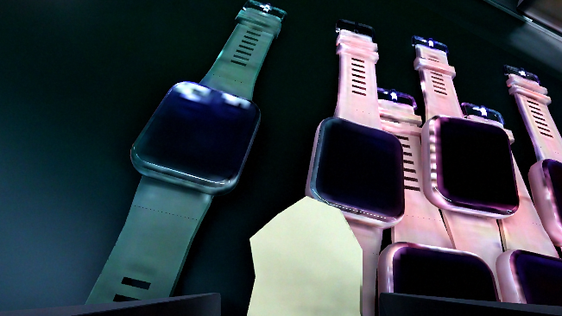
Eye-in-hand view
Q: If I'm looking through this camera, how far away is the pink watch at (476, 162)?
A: It's roughly 0.119 m from the lens.
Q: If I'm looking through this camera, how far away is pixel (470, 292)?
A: It's roughly 0.090 m from the lens.
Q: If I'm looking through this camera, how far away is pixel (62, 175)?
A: It's roughly 0.104 m from the lens.
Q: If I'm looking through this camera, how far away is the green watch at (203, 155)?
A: It's roughly 0.103 m from the lens.
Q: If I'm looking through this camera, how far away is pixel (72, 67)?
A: It's roughly 0.128 m from the lens.
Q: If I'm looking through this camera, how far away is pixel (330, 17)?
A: It's roughly 0.184 m from the lens.
